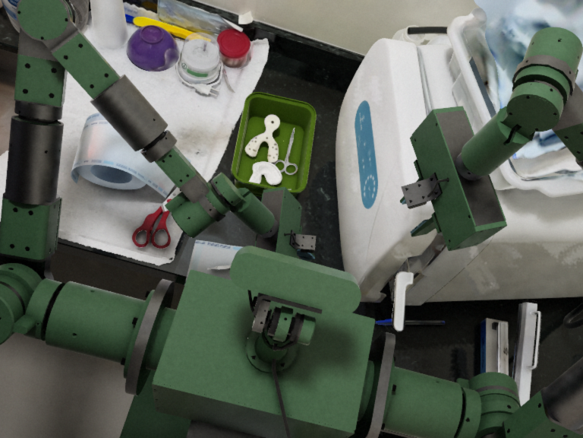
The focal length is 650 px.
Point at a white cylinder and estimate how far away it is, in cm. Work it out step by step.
Location: (107, 25)
Opposite edges: (92, 25), (125, 22)
Size in pixels = √((125 - 92)² + (25 - 22)²) = 33 px
Actual size ≈ 6.8 cm
Distance = focal length · actual size / size in pixels = 650 · 6.8 / 33 = 133.9 cm
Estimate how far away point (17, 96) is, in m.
0.874
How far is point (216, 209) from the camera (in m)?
0.957
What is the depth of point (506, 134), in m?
0.653
